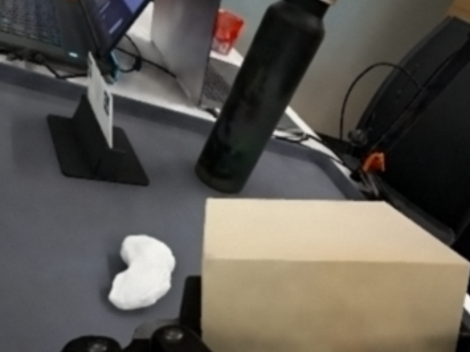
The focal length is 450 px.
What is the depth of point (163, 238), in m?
0.448
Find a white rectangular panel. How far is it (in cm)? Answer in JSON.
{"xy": [101, 94], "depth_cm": 47.5}
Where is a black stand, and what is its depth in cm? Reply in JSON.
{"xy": [77, 138], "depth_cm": 53.4}
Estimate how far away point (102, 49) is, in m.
0.707
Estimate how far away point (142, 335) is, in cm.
12.4
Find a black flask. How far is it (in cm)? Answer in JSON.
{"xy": [295, 24], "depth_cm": 46.9}
